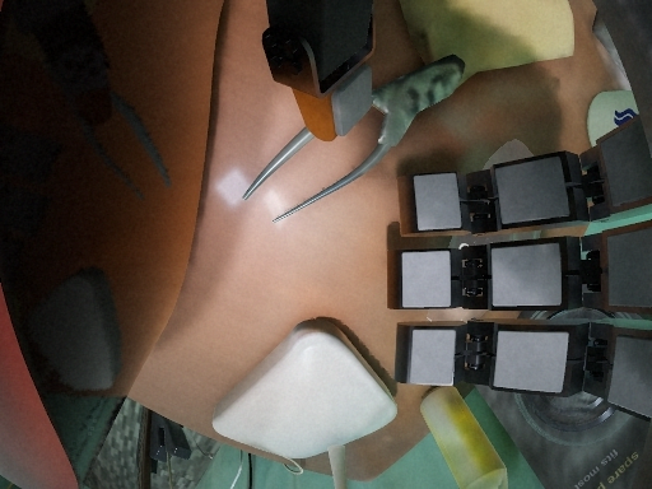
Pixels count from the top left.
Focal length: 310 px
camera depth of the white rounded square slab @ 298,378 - 0.18 meters
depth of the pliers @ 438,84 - 0.15 meters
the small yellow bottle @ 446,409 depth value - 0.20 meters
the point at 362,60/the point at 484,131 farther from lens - the point at 484,131
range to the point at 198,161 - 0.13 meters
